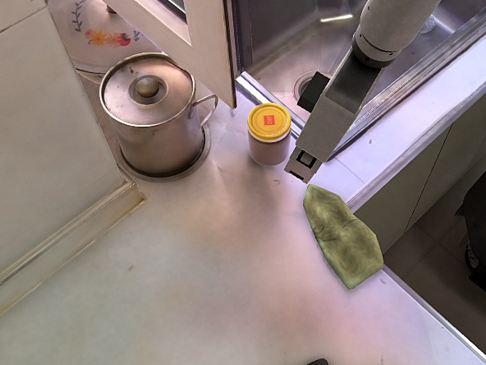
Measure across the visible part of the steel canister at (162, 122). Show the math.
Real size ≈ 19.1 cm
Edge pixels: (105, 75), (201, 155)
Size in pixels = √((201 − 105)² + (155 − 75)²) = 125 px
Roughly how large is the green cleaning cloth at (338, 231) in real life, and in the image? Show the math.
Real size ≈ 17.2 cm
Edge pixels: (307, 186), (370, 276)
Size in pixels = √((370 − 307)² + (276 − 186)²) = 110 px
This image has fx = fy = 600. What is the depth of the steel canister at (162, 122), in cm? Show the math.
Depth = focal length × real size ÷ size in pixels = 600 × 19.1 ÷ 125 = 91.7 cm
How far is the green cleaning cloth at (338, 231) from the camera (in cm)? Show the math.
Depth = focal length × real size ÷ size in pixels = 600 × 17.2 ÷ 110 = 93.8 cm
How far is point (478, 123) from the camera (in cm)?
143.4
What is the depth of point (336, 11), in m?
1.422
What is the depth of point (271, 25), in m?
1.302
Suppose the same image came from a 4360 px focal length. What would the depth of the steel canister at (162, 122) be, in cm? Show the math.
Depth = focal length × real size ÷ size in pixels = 4360 × 19.1 ÷ 125 = 666.2 cm
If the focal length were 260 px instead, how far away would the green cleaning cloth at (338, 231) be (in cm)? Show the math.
Depth = focal length × real size ÷ size in pixels = 260 × 17.2 ÷ 110 = 40.7 cm
